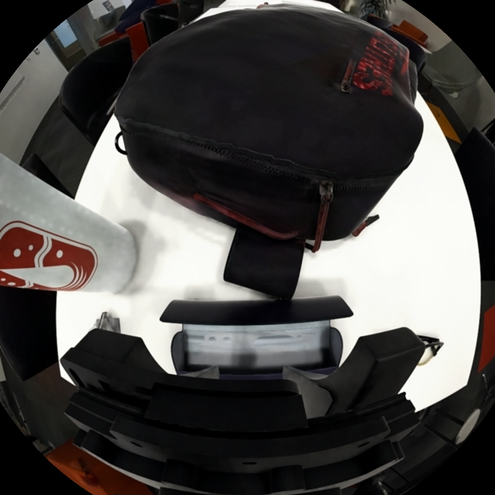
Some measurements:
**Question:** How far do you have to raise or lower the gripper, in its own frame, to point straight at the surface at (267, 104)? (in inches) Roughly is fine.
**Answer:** 7 up

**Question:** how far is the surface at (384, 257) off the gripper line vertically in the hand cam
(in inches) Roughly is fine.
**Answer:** 2 up

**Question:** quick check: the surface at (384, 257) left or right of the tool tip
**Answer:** right

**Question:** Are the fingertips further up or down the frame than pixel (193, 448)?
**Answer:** up

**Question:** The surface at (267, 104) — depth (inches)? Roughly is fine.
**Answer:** 4

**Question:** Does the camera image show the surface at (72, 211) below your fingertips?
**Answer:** no

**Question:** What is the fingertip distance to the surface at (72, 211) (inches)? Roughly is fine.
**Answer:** 8

